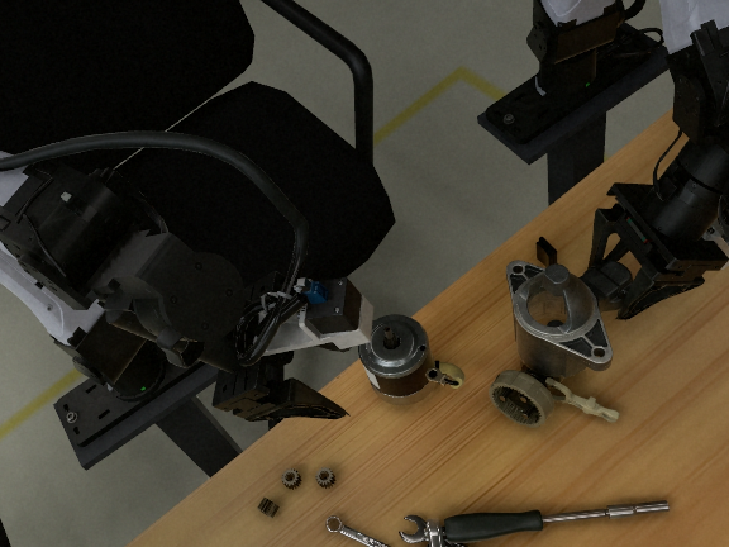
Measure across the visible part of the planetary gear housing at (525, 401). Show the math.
Actual span ~ 5.9 cm
Endpoints: (495, 378), (547, 418)
Span in pixels = sqrt((547 - 495)**2 + (418 - 378)**2) = 66 px
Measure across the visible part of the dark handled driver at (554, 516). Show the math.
Actual span ~ 19.4 cm
Endpoints: (445, 530), (668, 503)
Span in pixels = sqrt((668 - 445)**2 + (530 - 503)**2) = 225 px
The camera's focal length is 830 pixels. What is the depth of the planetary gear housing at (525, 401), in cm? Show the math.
Distance = focal length * actual span / span in pixels = 830 * 5.9 / 66 = 74.2 cm
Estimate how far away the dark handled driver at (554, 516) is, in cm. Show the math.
Distance = focal length * actual span / span in pixels = 830 * 19.4 / 225 = 71.6 cm
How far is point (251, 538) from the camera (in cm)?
82.8
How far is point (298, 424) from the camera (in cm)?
88.0
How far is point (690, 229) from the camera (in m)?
0.704
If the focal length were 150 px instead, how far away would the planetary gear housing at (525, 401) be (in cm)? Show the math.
Distance = focal length * actual span / span in pixels = 150 * 5.9 / 66 = 13.4 cm
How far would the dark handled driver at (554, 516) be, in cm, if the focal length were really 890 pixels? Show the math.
Distance = focal length * actual span / span in pixels = 890 * 19.4 / 225 = 76.7 cm
